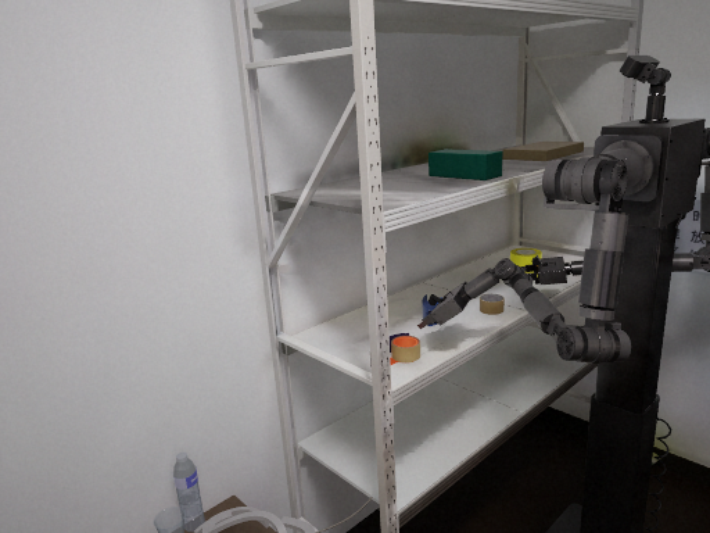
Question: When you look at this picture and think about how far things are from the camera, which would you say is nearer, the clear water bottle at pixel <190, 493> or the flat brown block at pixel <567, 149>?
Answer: It looks like the clear water bottle is nearer.

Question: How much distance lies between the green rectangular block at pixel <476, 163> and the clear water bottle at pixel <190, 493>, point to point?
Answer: Somewhere around 1.30 metres.

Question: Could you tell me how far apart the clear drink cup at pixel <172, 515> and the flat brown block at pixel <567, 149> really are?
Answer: Best guess: 1.85 metres.

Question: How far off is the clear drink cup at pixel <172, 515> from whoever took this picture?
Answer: I'd say 1.63 metres.

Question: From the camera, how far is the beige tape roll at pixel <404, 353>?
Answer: The camera is 1.58 metres from the beige tape roll at pixel <404, 353>.

